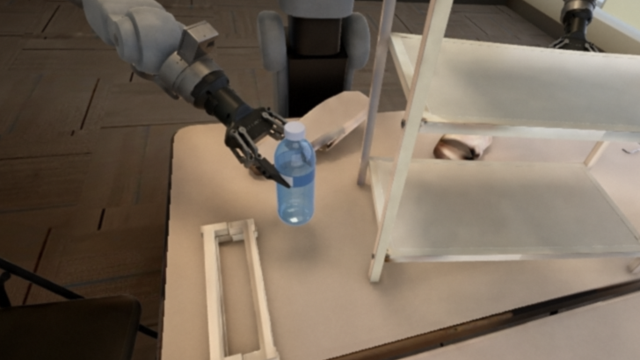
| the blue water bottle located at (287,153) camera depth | 56.9 cm |
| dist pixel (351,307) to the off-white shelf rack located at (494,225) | 29.5 cm |
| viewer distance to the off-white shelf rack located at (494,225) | 64.3 cm |
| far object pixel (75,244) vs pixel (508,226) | pixel (75,244) |
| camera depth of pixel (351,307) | 59.8 cm |
